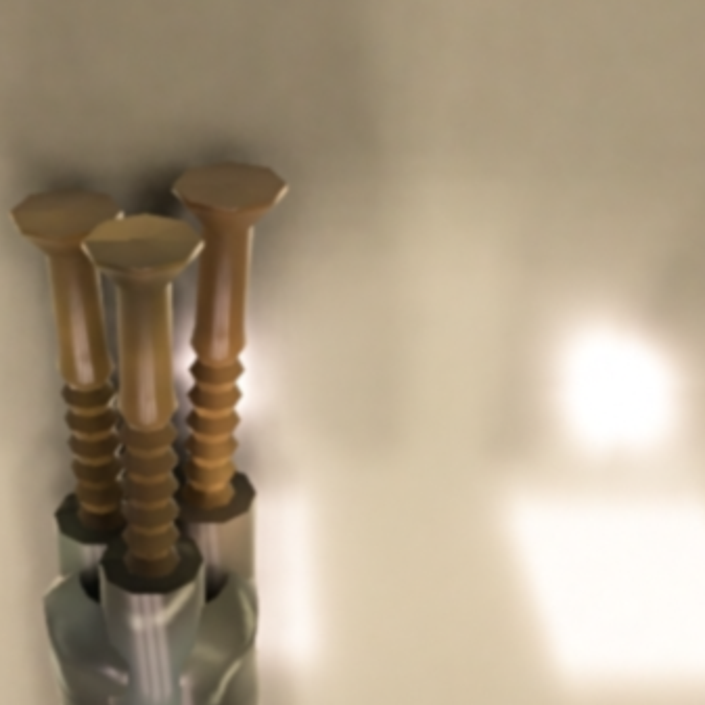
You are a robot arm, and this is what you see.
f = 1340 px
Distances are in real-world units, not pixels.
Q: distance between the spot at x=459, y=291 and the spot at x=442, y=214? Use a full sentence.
Between the spot at x=459, y=291 and the spot at x=442, y=214, the distance is 0.7cm.
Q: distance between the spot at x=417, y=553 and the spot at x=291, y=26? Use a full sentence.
Between the spot at x=417, y=553 and the spot at x=291, y=26, the distance is 4.7cm.
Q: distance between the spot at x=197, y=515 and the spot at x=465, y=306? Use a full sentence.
Between the spot at x=197, y=515 and the spot at x=465, y=306, the distance is 2.5cm.
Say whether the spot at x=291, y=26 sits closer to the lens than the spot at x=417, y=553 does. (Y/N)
Y
